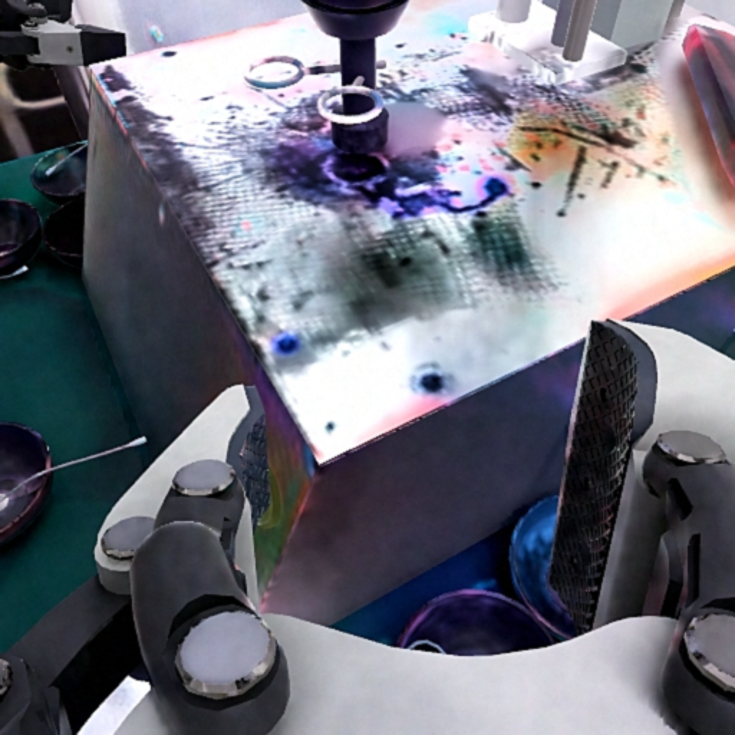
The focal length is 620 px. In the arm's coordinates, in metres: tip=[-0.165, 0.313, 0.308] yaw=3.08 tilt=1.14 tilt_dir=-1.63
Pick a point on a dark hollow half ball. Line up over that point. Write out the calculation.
Dark hollow half ball: pixel (32, 493)
Where the gripper would land: (393, 662)
Error right in the image ≈ -0.208 m
Error up in the image ≈ 0.091 m
Image right, in the arm's axes = (cos(yaw), sin(yaw)) = (cos(3.08), sin(3.08)) = (-0.998, 0.062)
Image up, in the arm's axes = (-sin(yaw), cos(yaw)) = (-0.062, -0.998)
Move = error right × image right + error up × image up = -0.208 × (-0.998, 0.062) + 0.091 × (-0.062, -0.998) = (0.202, -0.104) m
Goal = tip + move = (-0.165, 0.313) + (0.202, -0.104) = (0.037, 0.209) m
Length of the move = √(0.202² + (-0.104)²) = 0.227 m
Lined up to begin with (within 0.02 m)? 0.227 ≥ 0.02, so no
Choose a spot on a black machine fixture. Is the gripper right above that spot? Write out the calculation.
Black machine fixture: pixel (369, 128)
Where the gripper would land: (393, 662)
Error right in the image ≈ -0.009 m
Error up in the image ≈ 0.188 m
Image right, in the arm's axes = (cos(yaw), sin(yaw)) = (cos(3.08), sin(3.08)) = (-0.998, 0.062)
Image up, in the arm's axes = (-sin(yaw), cos(yaw)) = (-0.062, -0.998)
Move = error right × image right + error up × image up = -0.009 × (-0.998, 0.062) + 0.188 × (-0.062, -0.998) = (-0.003, -0.188) m
Goal = tip + move = (-0.165, 0.313) + (-0.003, -0.188) = (-0.168, 0.125) m
Length of the move = √((-0.003)² + (-0.188)²) = 0.188 m
Lined up (within 0.02 m)? 0.188 ≥ 0.02, so no
